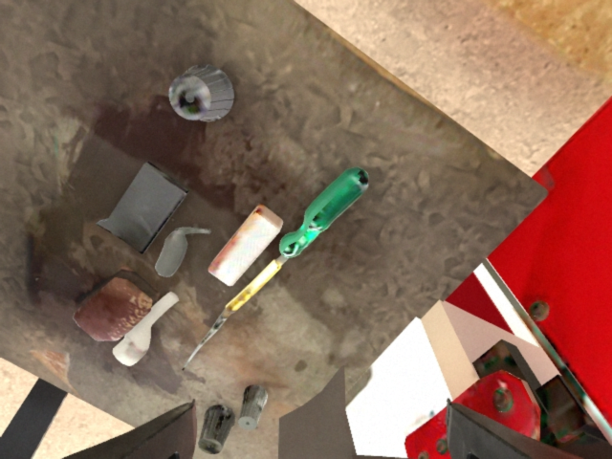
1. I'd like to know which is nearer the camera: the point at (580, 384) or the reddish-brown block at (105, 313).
point at (580, 384)
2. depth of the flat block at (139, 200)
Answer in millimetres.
412
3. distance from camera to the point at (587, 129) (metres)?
0.377
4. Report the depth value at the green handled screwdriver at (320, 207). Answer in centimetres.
37.2
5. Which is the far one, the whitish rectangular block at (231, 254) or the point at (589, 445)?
whitish rectangular block at (231, 254)
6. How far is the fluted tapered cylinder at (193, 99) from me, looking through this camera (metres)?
0.338
